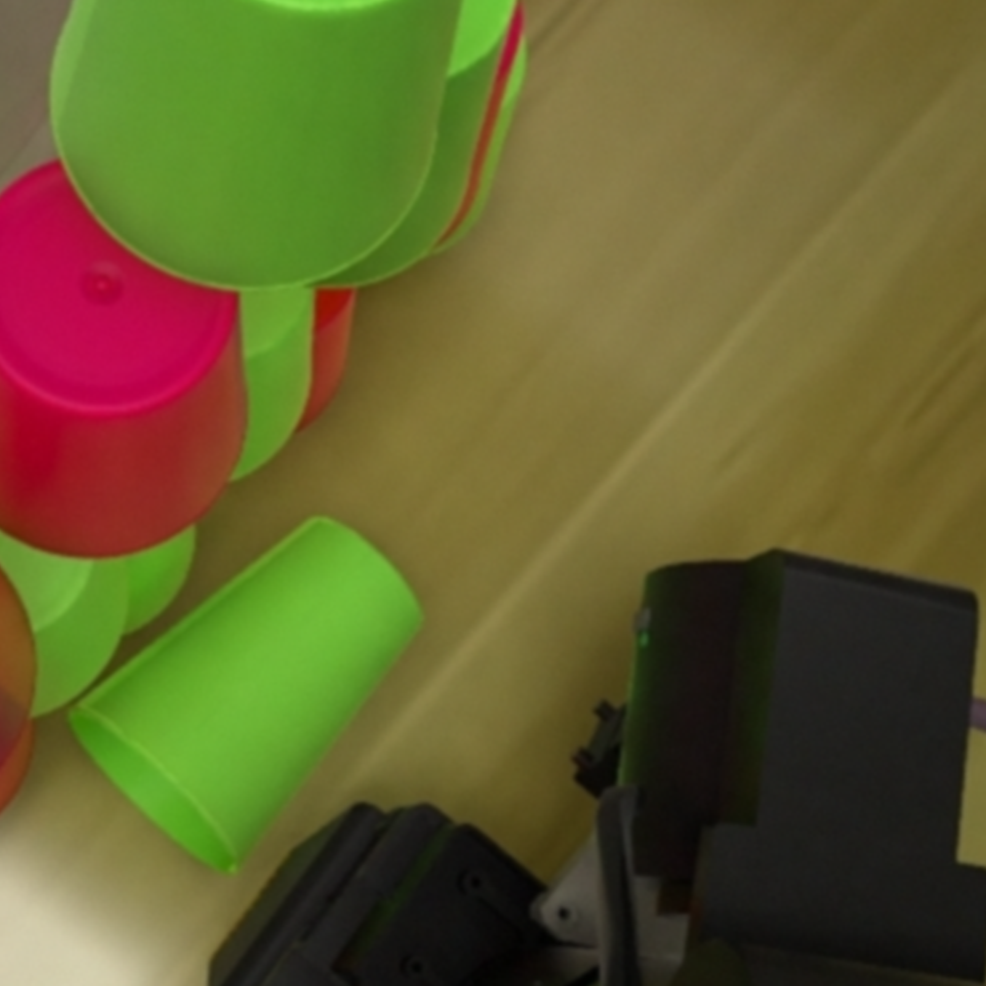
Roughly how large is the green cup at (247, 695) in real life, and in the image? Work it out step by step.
Physical size ≈ 9.8 cm
Edge pixels: (136, 807), (385, 557)
Size in the image = √((385 - 136)² + (807 - 557)²) = 353 px
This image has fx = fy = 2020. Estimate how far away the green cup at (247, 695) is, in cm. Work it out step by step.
Distance = focal length × physical size / size in the image = 2020 × 9.8 / 353 = 56.1 cm
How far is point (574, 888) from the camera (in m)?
0.445
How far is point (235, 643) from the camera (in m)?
0.509
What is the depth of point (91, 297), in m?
0.309
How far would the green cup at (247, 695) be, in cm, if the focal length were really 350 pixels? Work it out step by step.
Distance = focal length × physical size / size in the image = 350 × 9.8 / 353 = 9.7 cm
